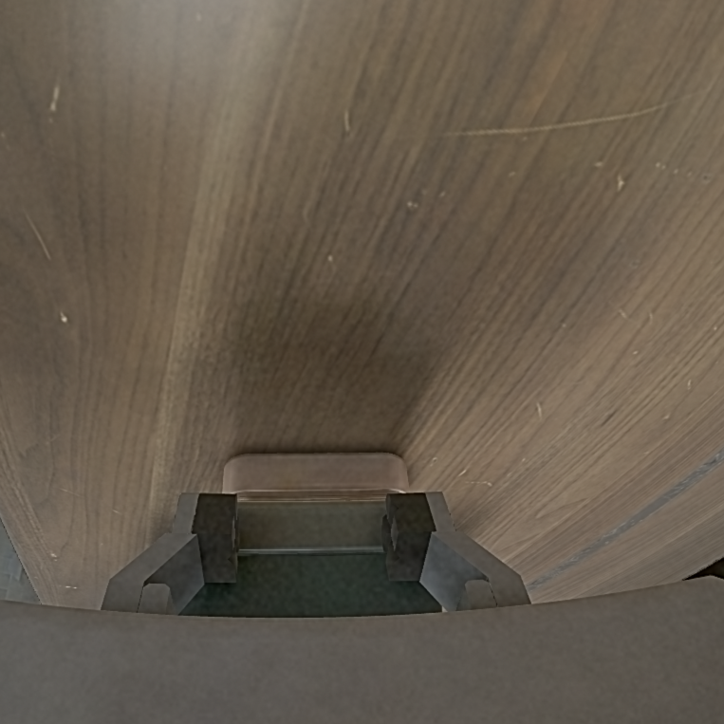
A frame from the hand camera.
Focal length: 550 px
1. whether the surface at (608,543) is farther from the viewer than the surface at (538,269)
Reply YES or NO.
YES
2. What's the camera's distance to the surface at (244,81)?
136 millimetres
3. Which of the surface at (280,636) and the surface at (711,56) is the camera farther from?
The surface at (711,56)
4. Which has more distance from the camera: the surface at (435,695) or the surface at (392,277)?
The surface at (392,277)
